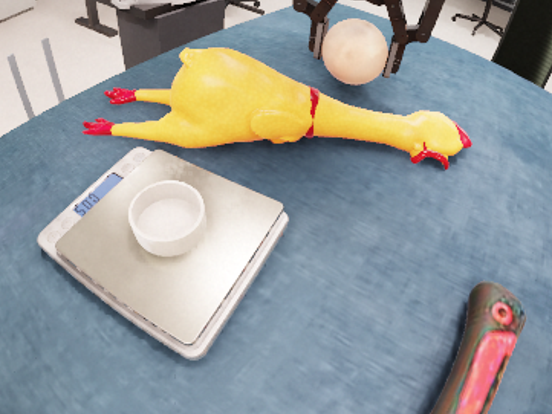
the yellow rubber chicken seen at [251, 90] depth value ... 229 millimetres
distance from camera to the light ball seen at [360, 49] ... 267 millimetres
the surface at [242, 61] depth ... 230 millimetres
the digital scale seen at [167, 298] depth (from camera) ... 159 millimetres
